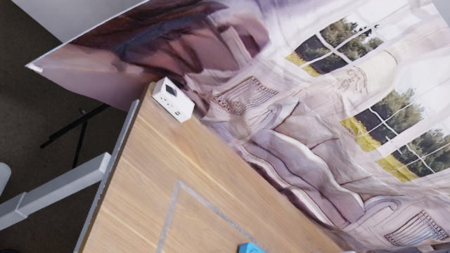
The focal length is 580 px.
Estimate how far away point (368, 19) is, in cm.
155.1
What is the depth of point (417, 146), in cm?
183.8
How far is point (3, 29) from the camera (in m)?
2.576
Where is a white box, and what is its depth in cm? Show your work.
Pixel: (181, 112)
Endpoints: (156, 84), (190, 116)
Apparent size = √((190 − 156)² + (116 − 84)²) = 47 px
Real size ≈ 15.2 cm
Depth = focal length × real size ÷ apparent size = 580 × 15.2 ÷ 47 = 187.6 cm
